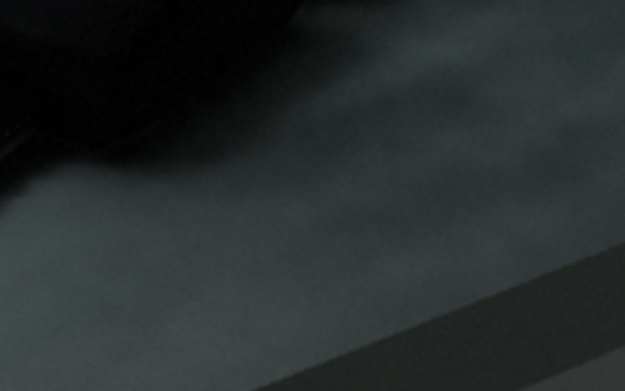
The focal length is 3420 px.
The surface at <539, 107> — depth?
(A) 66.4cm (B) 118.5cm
A
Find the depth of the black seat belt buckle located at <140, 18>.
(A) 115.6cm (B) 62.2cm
B
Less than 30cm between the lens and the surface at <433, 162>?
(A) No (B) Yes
A
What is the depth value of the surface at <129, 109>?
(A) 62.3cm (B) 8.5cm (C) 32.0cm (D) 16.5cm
A
